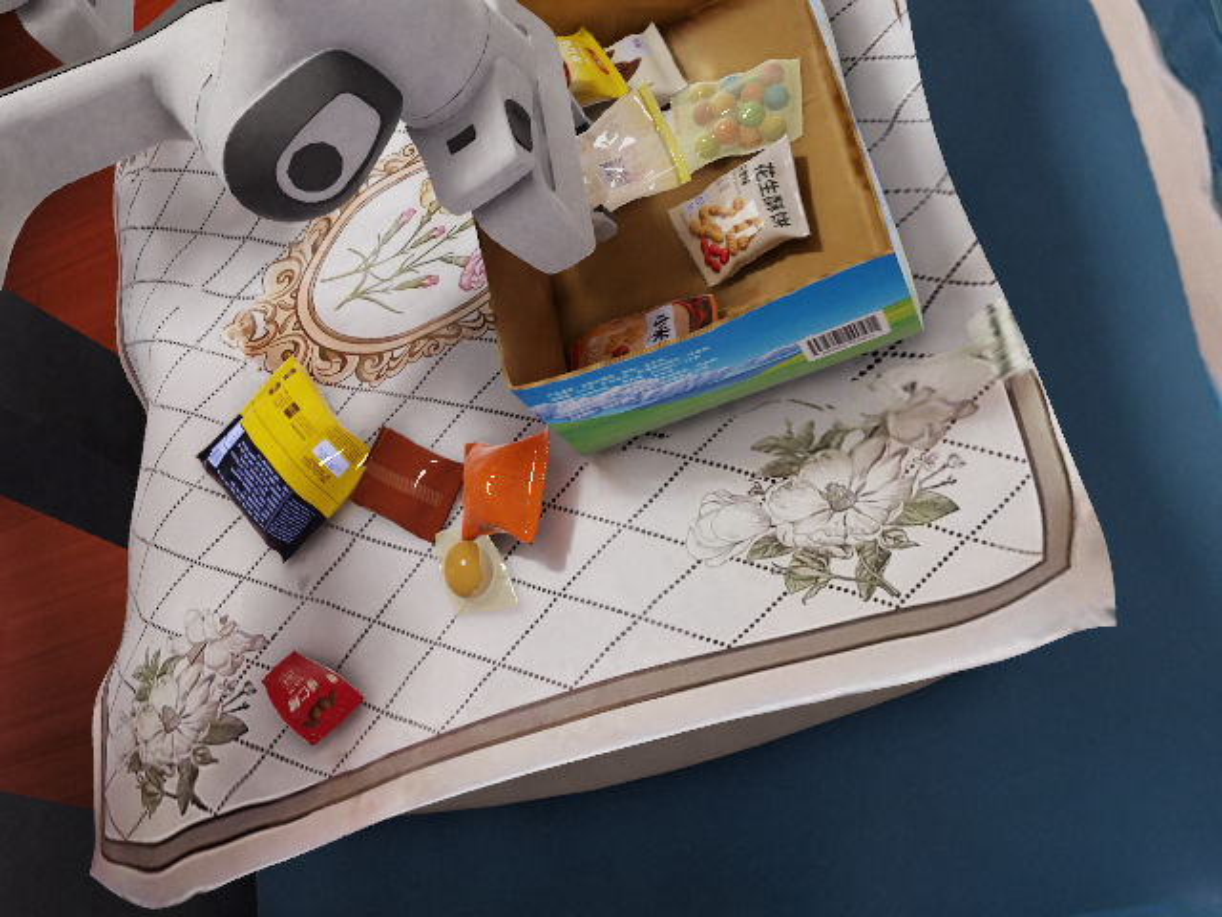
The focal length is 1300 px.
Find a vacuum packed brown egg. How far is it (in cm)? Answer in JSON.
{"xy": [476, 583], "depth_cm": 89.4}
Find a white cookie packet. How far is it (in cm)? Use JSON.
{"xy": [758, 203], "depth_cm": 88.6}
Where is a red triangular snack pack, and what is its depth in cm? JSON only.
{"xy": [306, 682], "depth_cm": 92.8}
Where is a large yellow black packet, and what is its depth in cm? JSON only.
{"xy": [296, 453], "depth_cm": 100.6}
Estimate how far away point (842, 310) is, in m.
0.794
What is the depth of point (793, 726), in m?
1.075
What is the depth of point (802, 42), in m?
0.953
